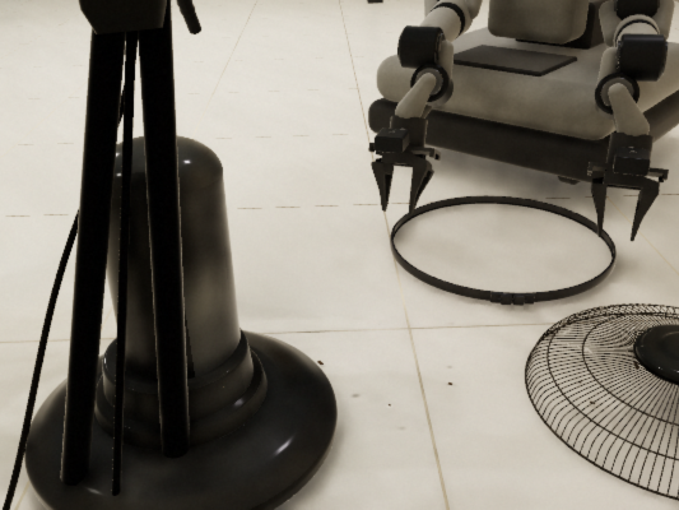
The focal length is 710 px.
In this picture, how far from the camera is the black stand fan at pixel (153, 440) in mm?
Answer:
roughly 642 mm
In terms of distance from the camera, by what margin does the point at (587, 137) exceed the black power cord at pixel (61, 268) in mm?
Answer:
roughly 584 mm
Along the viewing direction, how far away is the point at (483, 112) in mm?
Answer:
roughly 1262 mm
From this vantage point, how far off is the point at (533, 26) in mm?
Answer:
roughly 1311 mm
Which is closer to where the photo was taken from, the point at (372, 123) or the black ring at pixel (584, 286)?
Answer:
the black ring at pixel (584, 286)
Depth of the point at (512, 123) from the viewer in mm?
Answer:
roughly 1242 mm
